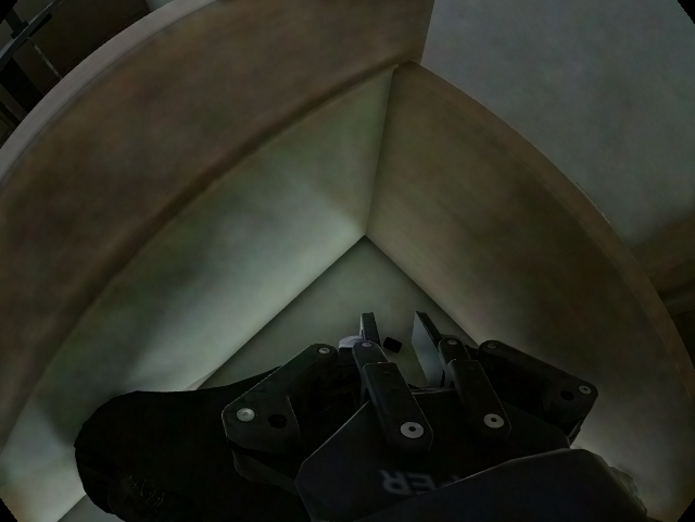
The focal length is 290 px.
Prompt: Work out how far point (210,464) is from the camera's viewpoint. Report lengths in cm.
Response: It's roughly 10.0 centimetres from the lens.

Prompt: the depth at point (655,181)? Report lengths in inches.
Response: Maybe 6.8 inches.

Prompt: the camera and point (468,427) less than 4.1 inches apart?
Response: Yes.

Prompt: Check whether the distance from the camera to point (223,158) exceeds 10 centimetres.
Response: No.

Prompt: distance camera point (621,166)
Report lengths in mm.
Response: 202 millimetres, roughly.

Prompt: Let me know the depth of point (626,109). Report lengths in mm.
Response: The depth is 158 millimetres.

